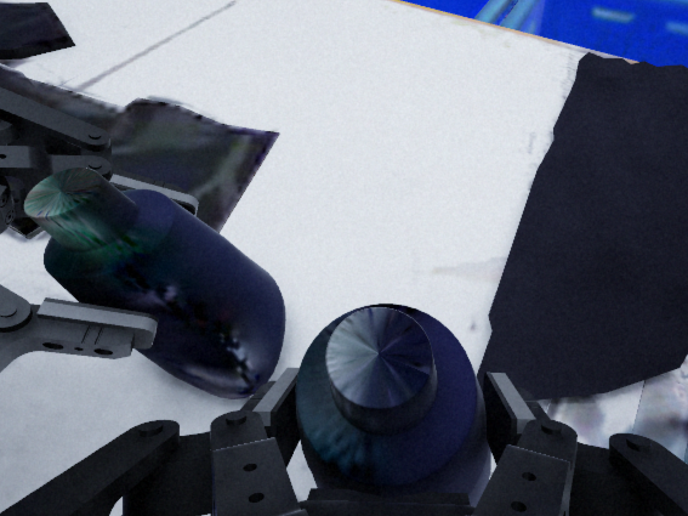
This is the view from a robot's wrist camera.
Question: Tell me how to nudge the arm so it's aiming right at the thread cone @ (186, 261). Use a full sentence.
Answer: Lining up the fingers on the thread cone @ (186, 261) means moving them 8.5 cm left and 4.7 cm up.

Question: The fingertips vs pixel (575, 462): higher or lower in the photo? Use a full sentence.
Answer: In the photo, the fingertips appear higher than pixel (575, 462).

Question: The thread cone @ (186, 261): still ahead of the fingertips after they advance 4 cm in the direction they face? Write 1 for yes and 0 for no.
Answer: 0

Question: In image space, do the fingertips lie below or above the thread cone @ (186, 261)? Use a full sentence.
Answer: The fingertips appear below the thread cone @ (186, 261) in the picture.

